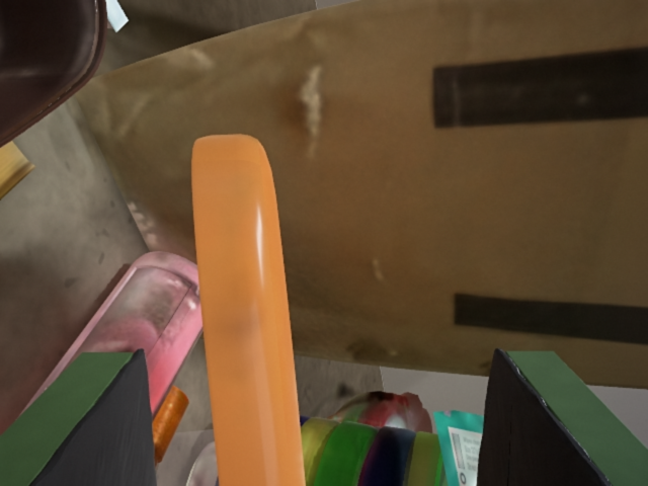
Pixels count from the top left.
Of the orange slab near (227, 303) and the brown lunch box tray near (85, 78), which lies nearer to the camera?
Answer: orange slab
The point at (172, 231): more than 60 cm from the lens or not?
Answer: no
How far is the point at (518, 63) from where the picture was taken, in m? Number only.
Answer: 0.305
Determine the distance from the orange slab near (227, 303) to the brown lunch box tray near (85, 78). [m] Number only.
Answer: 0.167
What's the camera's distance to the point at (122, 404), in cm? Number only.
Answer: 7.0
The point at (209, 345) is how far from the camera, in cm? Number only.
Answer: 13.4
